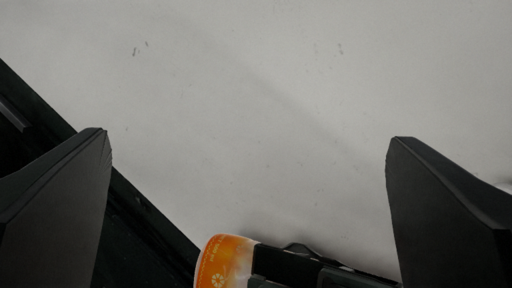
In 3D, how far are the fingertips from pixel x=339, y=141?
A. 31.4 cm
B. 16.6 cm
A
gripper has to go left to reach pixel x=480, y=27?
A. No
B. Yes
A
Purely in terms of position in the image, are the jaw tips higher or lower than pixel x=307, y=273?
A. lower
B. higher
B
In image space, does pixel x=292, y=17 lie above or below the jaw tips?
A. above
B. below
A
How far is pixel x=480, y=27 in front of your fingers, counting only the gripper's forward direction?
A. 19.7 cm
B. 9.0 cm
A
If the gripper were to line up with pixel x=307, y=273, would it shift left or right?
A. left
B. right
B
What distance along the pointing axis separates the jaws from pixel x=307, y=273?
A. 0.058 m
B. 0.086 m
A
